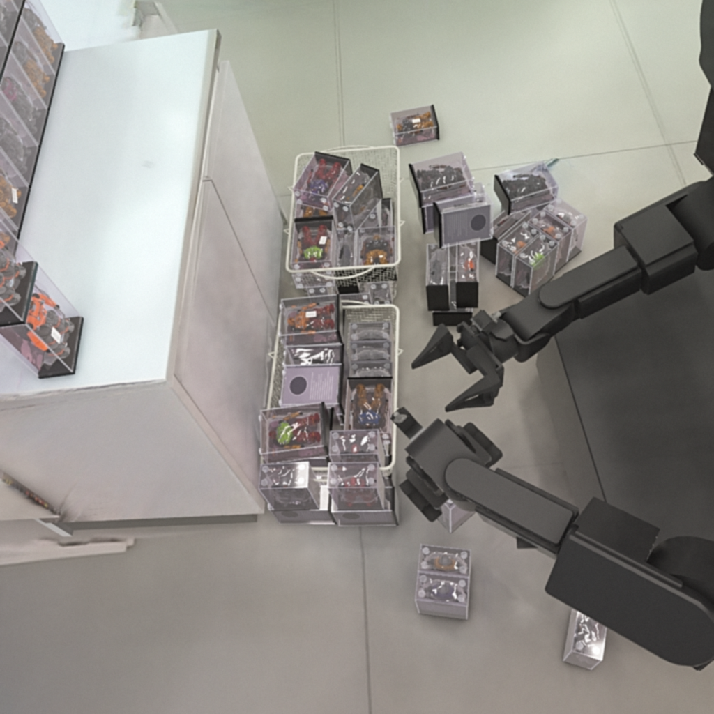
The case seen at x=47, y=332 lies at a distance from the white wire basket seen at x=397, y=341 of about 0.69 metres.
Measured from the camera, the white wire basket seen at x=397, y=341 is 1.35 metres away.
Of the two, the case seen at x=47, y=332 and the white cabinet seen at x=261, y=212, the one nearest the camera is the case.
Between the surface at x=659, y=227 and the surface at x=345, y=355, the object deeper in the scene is the surface at x=345, y=355.
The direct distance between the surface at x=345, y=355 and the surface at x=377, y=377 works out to 0.09 metres.
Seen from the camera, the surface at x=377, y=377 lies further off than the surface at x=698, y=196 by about 0.27 metres.
